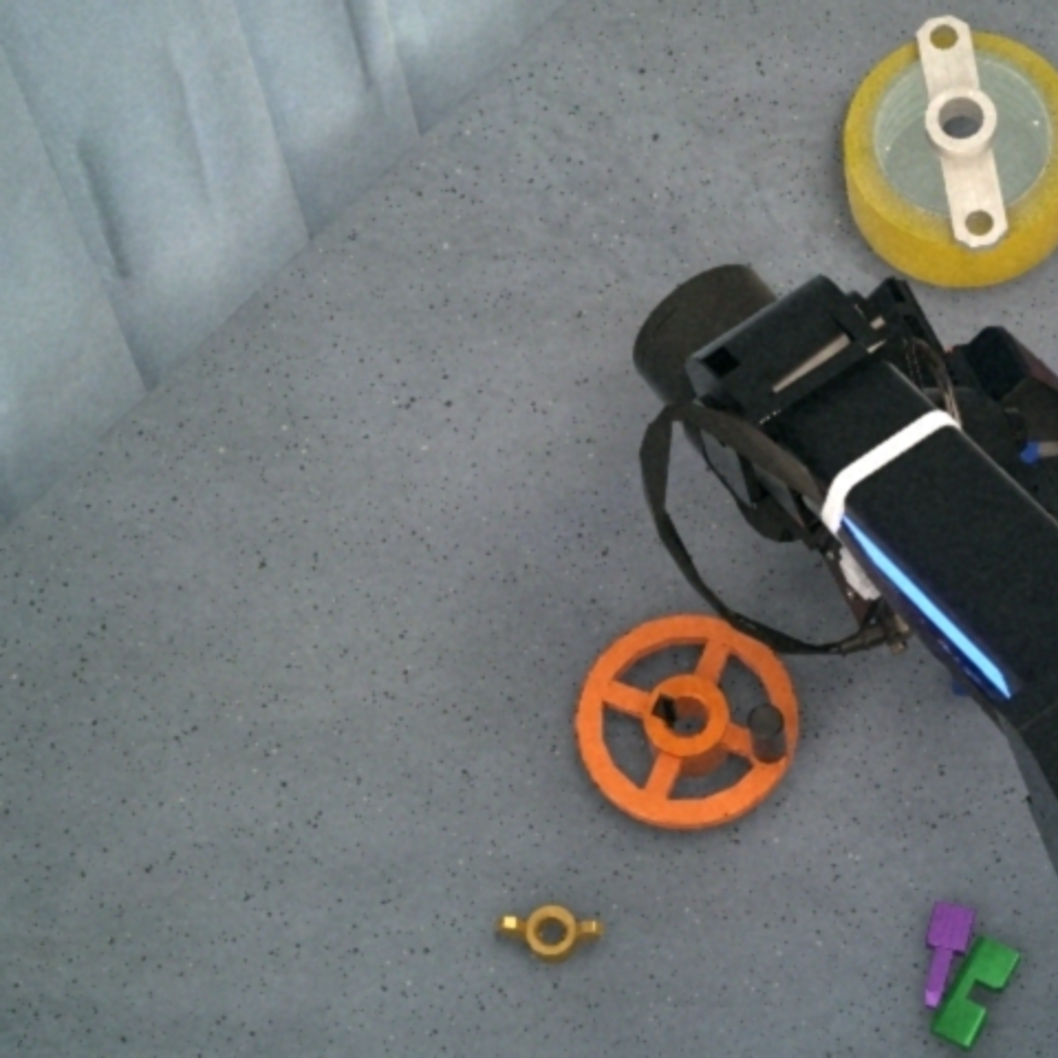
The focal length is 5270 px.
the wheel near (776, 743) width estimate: 0.1m
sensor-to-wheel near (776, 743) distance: 2.3m
